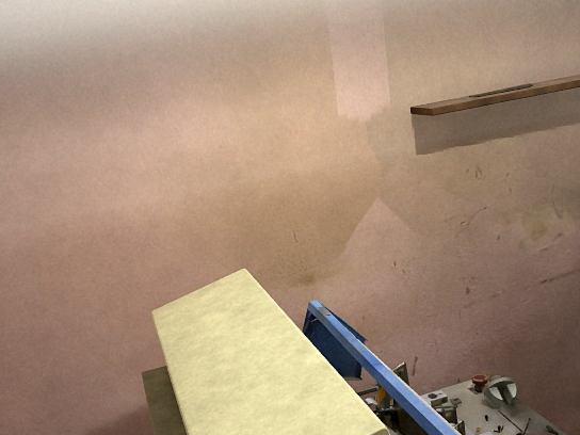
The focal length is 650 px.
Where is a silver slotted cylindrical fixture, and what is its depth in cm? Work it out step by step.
Location: (501, 385)
Edge pixels: (483, 391), (517, 391)
Size in the image = 517 - 483 = 34 px
Physical size ≈ 7.8 cm
Distance = focal length × physical size / size in the image = 650 × 7.8 / 34 = 149.1 cm
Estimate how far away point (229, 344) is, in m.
1.162
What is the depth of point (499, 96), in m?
1.726
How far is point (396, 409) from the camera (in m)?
1.351
